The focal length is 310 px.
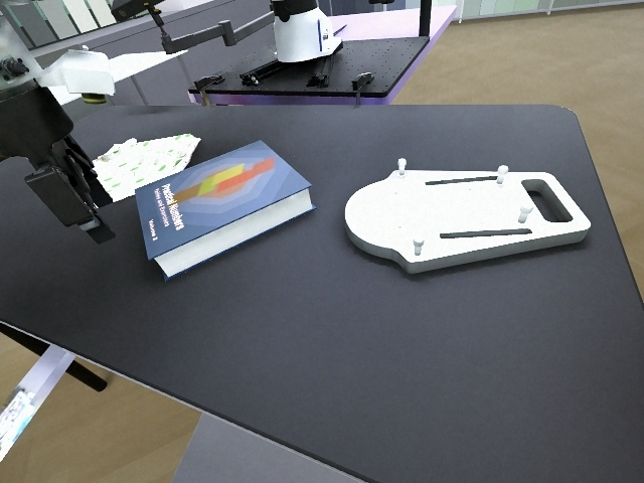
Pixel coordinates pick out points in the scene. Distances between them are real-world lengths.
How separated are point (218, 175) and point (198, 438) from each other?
46.2 centimetres

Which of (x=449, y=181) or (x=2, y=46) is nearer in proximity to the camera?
(x=2, y=46)

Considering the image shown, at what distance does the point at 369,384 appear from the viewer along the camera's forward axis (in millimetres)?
285

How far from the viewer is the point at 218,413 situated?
0.288 metres

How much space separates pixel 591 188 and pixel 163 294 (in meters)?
0.586

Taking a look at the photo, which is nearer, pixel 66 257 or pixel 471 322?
pixel 471 322

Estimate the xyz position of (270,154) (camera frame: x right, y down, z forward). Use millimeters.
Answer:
(-90, -151, 542)

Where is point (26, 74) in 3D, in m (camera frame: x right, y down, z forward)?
(-0.271, -0.153, 0.287)

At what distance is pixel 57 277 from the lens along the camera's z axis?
460mm

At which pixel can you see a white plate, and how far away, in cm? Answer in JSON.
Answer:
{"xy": [474, 228], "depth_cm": 37.4}

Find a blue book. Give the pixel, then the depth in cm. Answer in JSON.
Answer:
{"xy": [205, 211], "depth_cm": 44.5}

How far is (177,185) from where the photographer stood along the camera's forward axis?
513 millimetres

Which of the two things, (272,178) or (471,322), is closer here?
(471,322)

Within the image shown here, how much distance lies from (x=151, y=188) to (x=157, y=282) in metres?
0.183

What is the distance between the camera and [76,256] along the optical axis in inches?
19.29

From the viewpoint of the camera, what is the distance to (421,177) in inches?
18.16

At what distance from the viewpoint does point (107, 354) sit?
35.1cm

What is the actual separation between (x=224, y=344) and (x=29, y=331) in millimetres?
268

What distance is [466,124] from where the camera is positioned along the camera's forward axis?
1.977 ft
